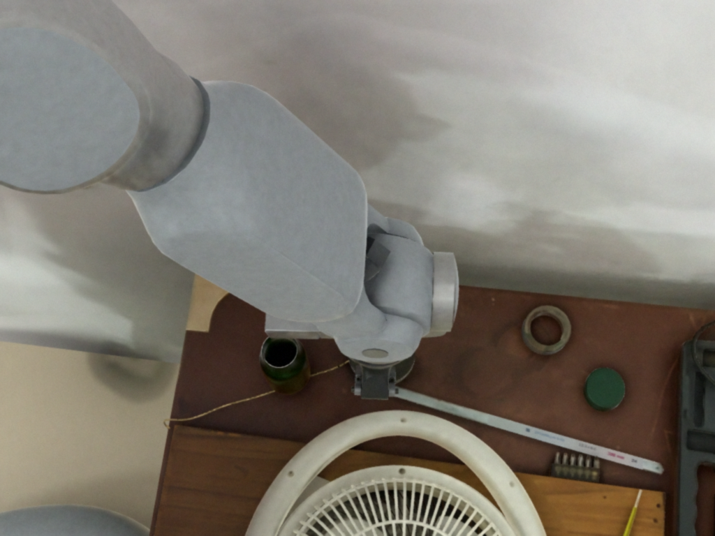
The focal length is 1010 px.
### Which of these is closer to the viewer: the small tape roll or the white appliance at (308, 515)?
The white appliance.

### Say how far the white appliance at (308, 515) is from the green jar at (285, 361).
19.7 cm.

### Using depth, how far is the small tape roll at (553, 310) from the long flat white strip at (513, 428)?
13.0 cm.

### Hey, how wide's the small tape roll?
5.1 cm.

